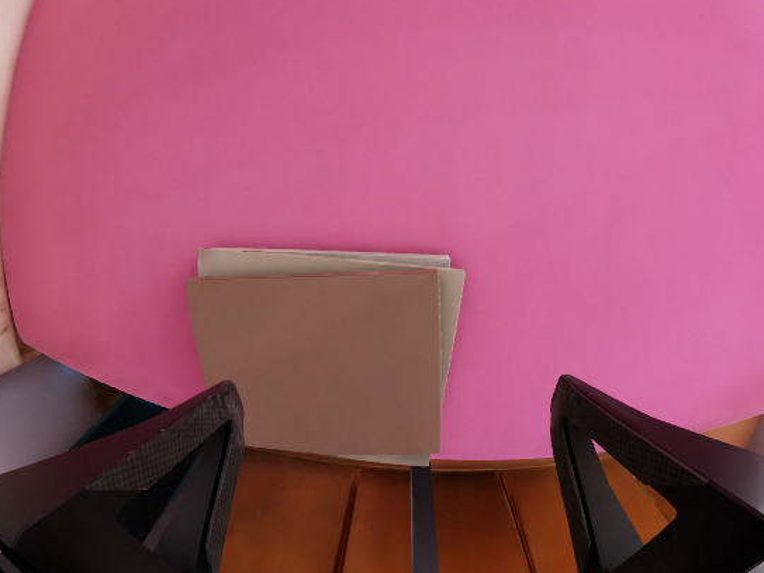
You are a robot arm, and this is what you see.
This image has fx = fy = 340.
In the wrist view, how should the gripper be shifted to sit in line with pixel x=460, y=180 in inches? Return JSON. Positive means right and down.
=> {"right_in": 2.5, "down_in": -0.9}
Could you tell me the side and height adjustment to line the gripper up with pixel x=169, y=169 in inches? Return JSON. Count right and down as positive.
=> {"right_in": -9.8, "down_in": -1.8}
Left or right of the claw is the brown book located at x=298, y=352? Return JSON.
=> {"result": "left"}
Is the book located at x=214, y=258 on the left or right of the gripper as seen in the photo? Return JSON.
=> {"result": "left"}
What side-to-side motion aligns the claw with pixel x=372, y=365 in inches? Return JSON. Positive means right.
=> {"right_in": -0.7}
